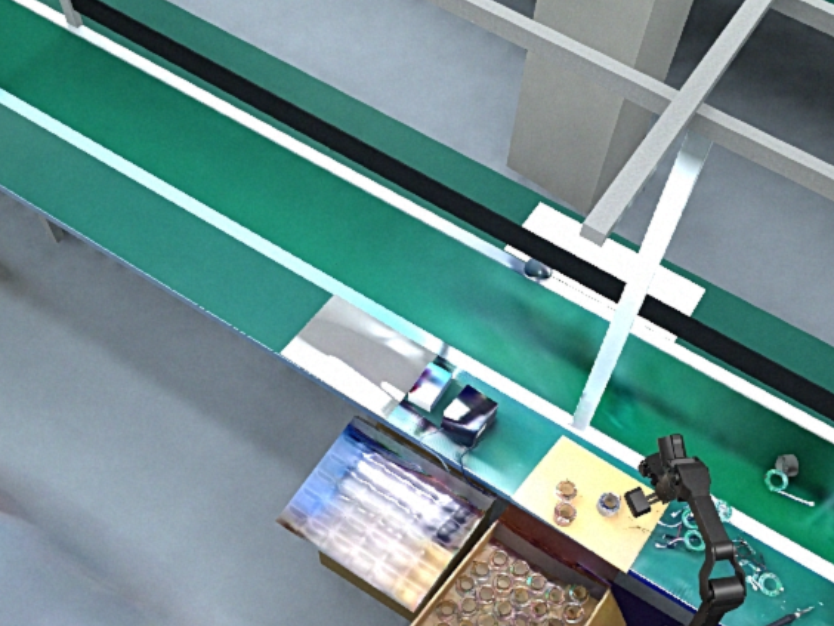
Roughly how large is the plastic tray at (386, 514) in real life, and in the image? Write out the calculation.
Actual span ≈ 44.7 cm
Edges: (318, 464), (455, 555)
Apparent span = √((455 − 318)² + (555 − 464)²) = 164 px
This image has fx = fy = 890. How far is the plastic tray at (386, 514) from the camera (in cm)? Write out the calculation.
Distance from the camera = focal length × actual span ÷ apparent span = 890 × 44.7 ÷ 164 = 242.6 cm
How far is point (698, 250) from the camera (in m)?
3.601
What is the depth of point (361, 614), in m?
2.777
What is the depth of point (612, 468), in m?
2.288
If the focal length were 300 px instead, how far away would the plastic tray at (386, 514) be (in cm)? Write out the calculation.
Distance from the camera = focal length × actual span ÷ apparent span = 300 × 44.7 ÷ 164 = 81.8 cm
